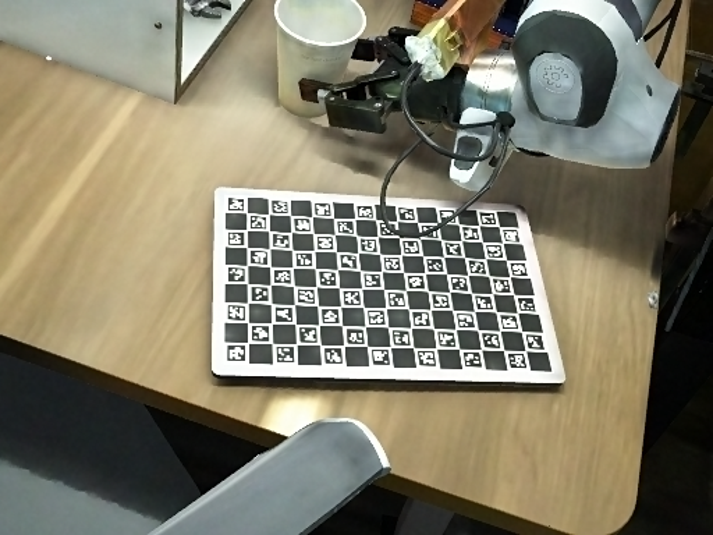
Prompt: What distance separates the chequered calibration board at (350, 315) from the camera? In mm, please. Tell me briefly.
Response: Approximately 829 mm.

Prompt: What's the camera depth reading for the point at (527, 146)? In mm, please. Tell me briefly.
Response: 872 mm.

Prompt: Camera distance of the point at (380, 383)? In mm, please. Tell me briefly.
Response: I'd say 812 mm.

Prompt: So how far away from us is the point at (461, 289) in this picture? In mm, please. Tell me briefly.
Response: Roughly 868 mm from the viewpoint.

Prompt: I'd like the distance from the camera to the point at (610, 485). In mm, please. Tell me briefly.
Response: Looks like 788 mm.

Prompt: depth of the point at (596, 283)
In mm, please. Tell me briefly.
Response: About 921 mm from the camera.

